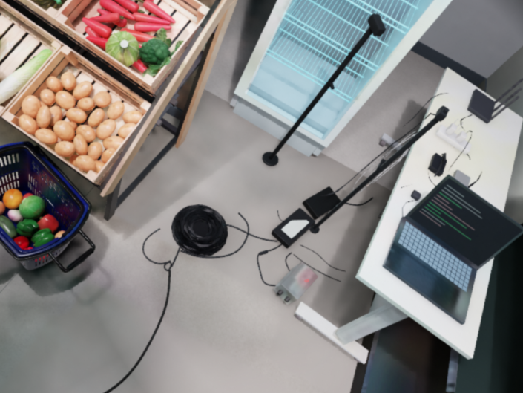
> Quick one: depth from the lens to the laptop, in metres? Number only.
1.83
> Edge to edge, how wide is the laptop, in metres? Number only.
0.34
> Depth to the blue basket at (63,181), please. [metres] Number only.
1.91
